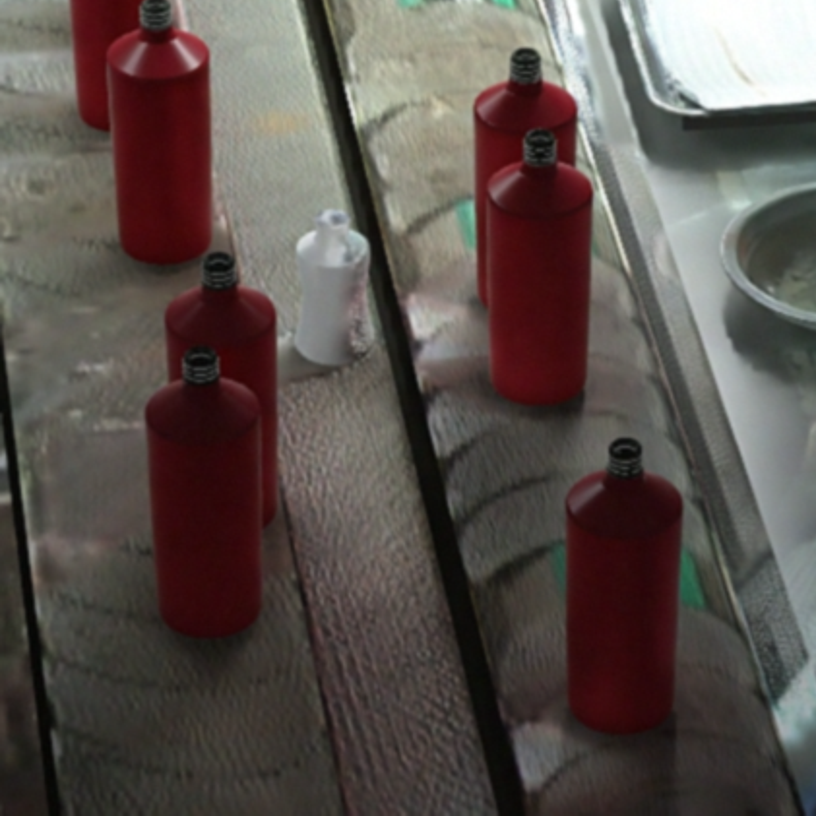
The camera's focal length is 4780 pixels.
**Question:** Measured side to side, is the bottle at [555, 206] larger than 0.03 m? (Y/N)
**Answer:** Y

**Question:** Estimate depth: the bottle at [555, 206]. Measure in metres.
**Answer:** 3.45 m

